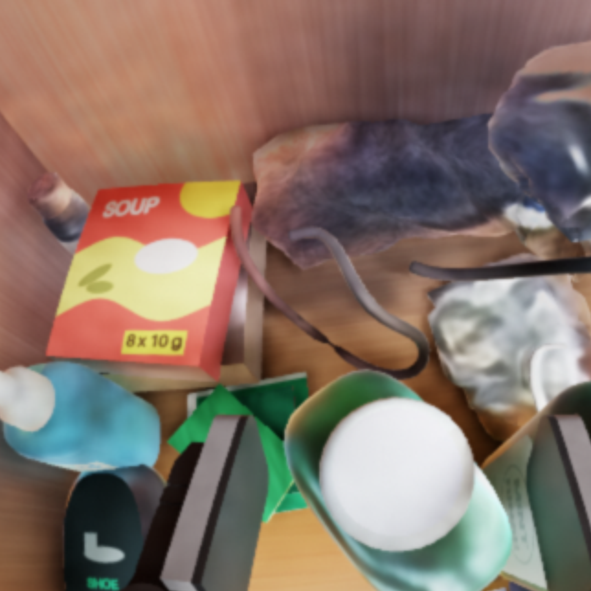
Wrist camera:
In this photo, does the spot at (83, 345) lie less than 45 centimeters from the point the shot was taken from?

Yes

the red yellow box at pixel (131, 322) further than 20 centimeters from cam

Yes

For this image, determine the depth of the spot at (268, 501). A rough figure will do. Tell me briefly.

27 centimeters.

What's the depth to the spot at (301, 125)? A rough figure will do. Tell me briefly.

About 31 centimeters.

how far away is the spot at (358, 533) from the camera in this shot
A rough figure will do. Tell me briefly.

About 9 centimeters.

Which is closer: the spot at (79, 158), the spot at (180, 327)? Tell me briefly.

The spot at (180, 327) is closer to the camera.

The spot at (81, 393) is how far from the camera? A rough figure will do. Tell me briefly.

23 centimeters.

